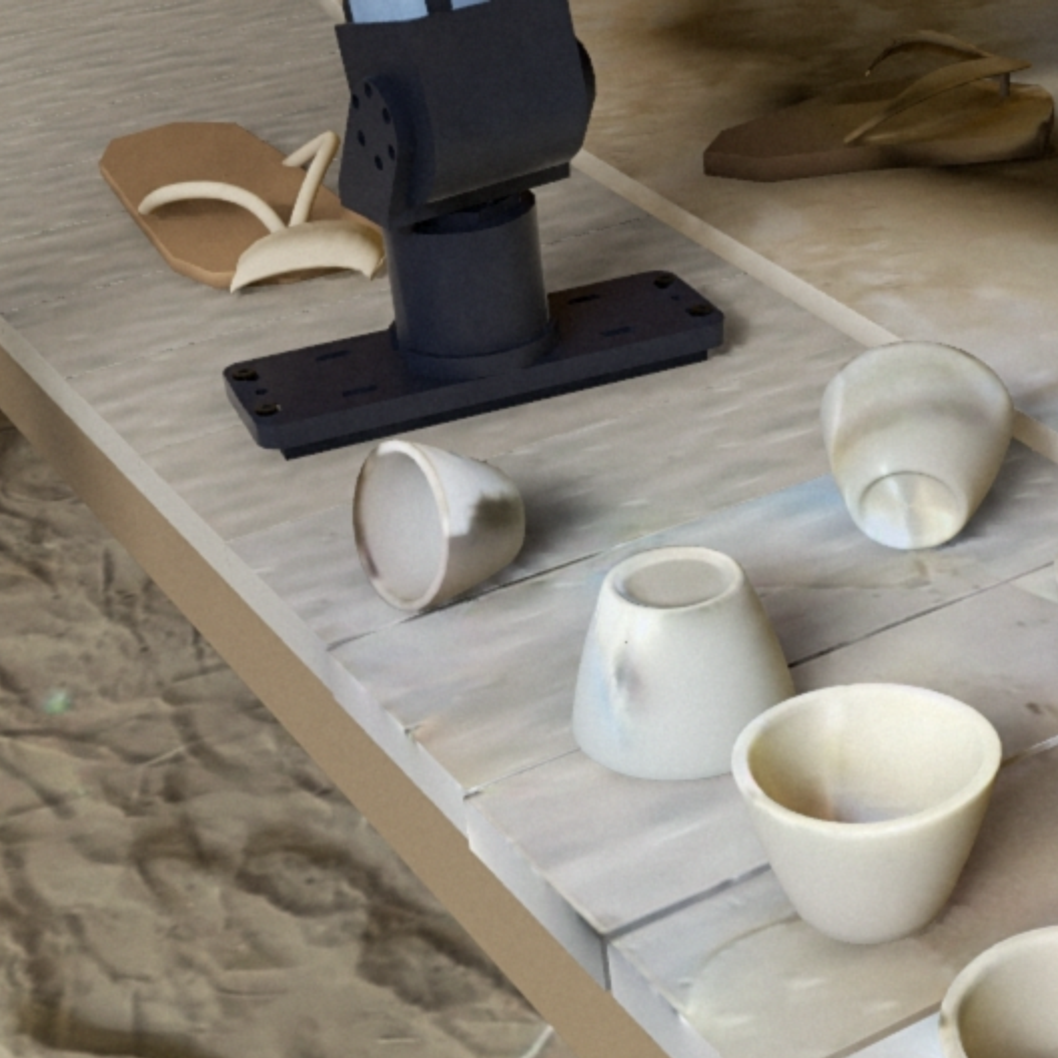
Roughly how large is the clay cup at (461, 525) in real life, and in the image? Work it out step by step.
Actual span ≈ 6.1 cm
Opposite edges: (353, 525), (524, 525)
Span in pixels = 524 - 353 = 171 px
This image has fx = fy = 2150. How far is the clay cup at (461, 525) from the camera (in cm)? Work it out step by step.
Distance from the camera = focal length * actual span / span in pixels = 2150 * 6.1 / 171 = 76.7 cm
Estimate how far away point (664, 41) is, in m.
1.240
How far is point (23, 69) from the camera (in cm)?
132.6
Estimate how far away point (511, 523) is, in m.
0.734
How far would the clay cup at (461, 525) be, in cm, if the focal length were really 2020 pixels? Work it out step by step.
Distance from the camera = focal length * actual span / span in pixels = 2020 * 6.1 / 171 = 72.1 cm
